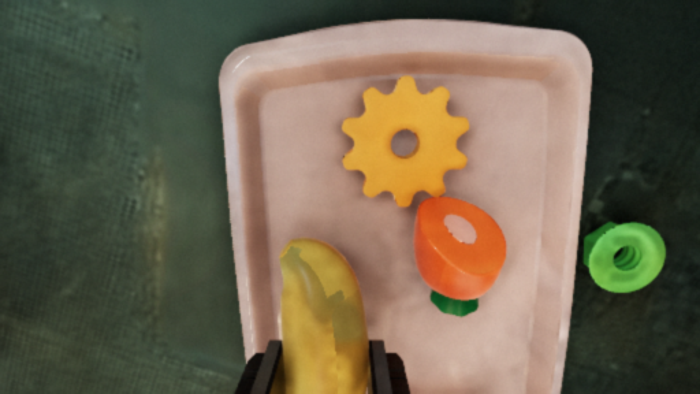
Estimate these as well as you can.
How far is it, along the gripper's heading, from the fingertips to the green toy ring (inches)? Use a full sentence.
Along where the gripper points, the separation between its tips and the green toy ring is 0.9 inches.
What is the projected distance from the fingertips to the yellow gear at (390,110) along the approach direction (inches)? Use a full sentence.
The axial distance from the jaws to the yellow gear at (390,110) is 0.9 inches.
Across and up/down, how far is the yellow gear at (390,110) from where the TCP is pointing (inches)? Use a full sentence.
You point straight at the yellow gear at (390,110) after moving 1.0 inches to the right and 4.1 inches up.
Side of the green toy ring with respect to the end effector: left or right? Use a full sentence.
Relative to the gripper, the green toy ring is on the right.
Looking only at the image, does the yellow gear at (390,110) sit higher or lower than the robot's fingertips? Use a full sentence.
In the image, the yellow gear at (390,110) appears higher than the robot's fingertips.
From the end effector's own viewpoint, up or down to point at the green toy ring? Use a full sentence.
To point straight at the green toy ring, the robot's hand shifts in its camera picture up.
